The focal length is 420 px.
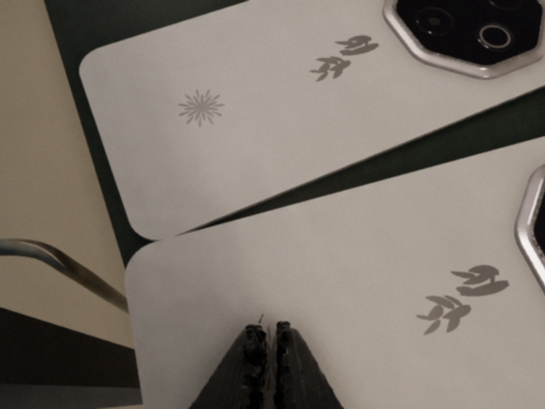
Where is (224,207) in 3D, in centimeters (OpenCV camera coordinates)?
(-1.4, 0.1, 11.9)

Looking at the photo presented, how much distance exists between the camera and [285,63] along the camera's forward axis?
0.140 metres

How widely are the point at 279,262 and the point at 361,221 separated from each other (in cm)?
2.6

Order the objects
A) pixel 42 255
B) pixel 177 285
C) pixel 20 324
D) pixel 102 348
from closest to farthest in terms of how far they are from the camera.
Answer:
pixel 177 285
pixel 20 324
pixel 102 348
pixel 42 255

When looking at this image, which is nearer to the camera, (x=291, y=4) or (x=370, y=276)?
(x=370, y=276)

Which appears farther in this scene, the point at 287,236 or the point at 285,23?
the point at 285,23

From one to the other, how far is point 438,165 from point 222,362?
0.280 feet

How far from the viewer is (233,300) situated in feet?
0.354

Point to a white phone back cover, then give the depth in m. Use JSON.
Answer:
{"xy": [276, 64], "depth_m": 0.140}

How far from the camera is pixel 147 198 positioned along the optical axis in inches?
4.71

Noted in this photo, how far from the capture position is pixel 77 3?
0.154 meters

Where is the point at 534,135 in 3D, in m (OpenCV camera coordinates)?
(0.082, -0.021, 0.131)

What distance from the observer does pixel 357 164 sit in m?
0.127

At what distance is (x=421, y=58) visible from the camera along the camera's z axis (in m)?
0.140

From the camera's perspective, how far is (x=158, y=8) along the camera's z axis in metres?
0.154

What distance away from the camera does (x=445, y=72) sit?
0.139 metres

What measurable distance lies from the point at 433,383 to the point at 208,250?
6.5cm

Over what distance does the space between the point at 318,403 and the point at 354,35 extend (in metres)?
0.123
